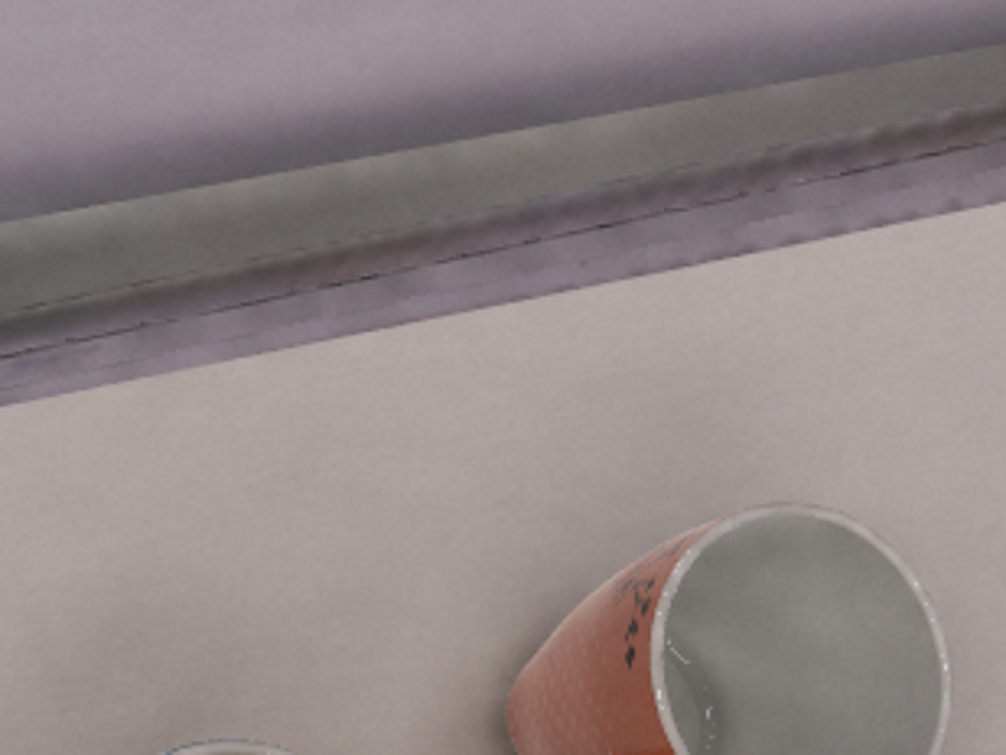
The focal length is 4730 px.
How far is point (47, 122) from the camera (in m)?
1.102
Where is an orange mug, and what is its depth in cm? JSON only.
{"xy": [662, 724], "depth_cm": 110.2}
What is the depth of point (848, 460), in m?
1.254
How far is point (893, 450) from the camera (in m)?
1.260
